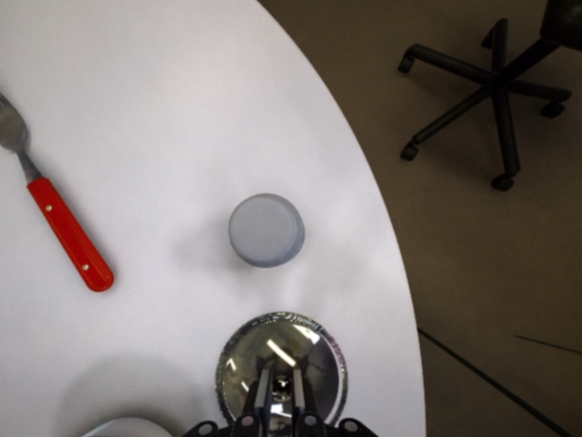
> Please tell me the depth of the fork near x=75, y=244 as seen from the camera. Use cm.
15.5 cm
> The surface at x=551, y=158: how much farther than the surface at x=274, y=36 in cm?
73.9 cm
> Between the fork near x=75, y=244 and the grey stepped cylinder near x=251, y=226, what's the distance in cm?
14.5 cm
> The surface at x=264, y=111 farther than the grey stepped cylinder near x=251, y=226 by in cm?
8.0 cm
> From where the camera stands, is the surface at x=496, y=290 or the surface at x=166, y=162 closer?
the surface at x=166, y=162
> Quick one: depth of the surface at x=20, y=19 in cm?
18.1 cm
> Give an estimate of the distance between the surface at x=551, y=158 and the surface at x=20, y=19. Use cm.
145.3 cm
